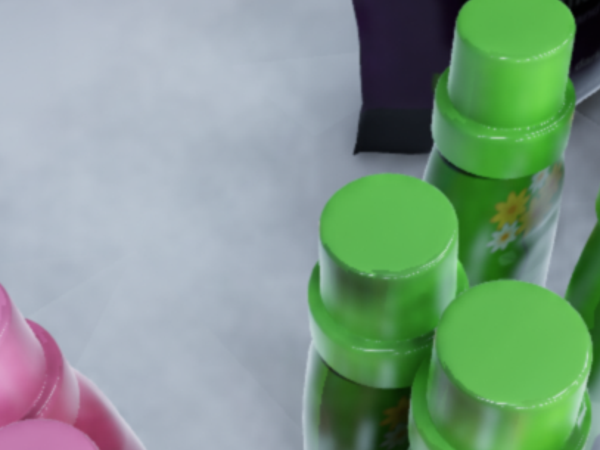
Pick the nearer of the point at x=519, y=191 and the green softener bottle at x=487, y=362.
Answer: the green softener bottle at x=487, y=362
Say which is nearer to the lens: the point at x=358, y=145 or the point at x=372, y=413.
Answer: the point at x=372, y=413
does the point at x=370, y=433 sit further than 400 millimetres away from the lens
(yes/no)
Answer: no
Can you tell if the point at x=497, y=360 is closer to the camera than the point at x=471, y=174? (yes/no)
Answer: yes
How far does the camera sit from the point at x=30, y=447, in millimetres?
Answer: 186 millimetres
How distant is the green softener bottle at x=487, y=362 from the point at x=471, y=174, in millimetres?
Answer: 104 millimetres
